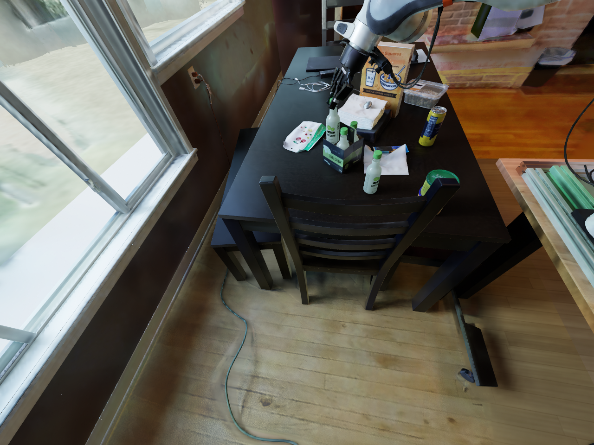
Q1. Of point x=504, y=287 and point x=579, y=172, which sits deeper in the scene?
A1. point x=504, y=287

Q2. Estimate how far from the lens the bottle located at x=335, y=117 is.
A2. 0.809 m

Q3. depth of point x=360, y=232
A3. 0.652 m

